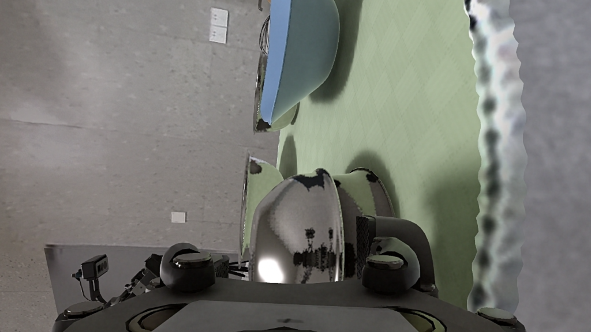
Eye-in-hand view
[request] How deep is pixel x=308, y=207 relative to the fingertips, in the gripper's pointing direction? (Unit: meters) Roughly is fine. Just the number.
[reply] 0.03
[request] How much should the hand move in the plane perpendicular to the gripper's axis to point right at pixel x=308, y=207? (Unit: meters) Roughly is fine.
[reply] right: 0.01 / up: 0.03
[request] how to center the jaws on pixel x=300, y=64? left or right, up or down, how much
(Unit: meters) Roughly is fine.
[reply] right: 0.01 / up: 0.15
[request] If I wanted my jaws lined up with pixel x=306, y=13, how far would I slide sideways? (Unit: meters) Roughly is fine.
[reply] right: 0.01
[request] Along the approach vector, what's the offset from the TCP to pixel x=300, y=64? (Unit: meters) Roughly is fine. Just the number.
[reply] 0.12
